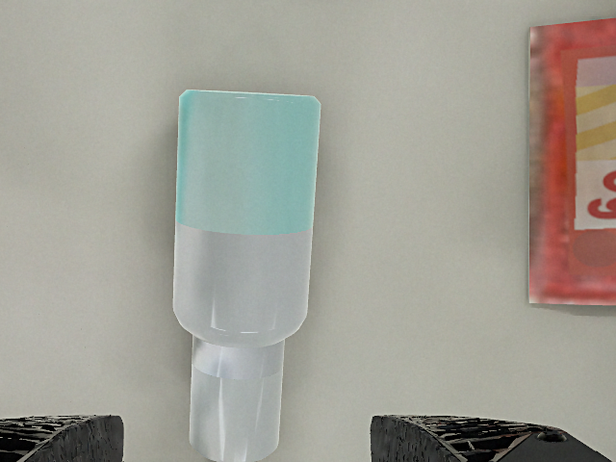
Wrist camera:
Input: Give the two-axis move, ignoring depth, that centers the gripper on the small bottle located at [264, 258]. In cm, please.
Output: right by 0.4, up by 4.4
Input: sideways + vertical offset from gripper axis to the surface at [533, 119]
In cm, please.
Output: right by 8.6, up by 8.5
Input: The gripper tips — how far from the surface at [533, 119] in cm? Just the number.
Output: 12.6
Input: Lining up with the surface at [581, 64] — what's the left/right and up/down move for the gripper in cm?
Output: right by 9.7, up by 10.0
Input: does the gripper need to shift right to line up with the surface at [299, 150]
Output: Yes.
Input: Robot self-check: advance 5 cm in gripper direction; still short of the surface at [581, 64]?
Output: No.
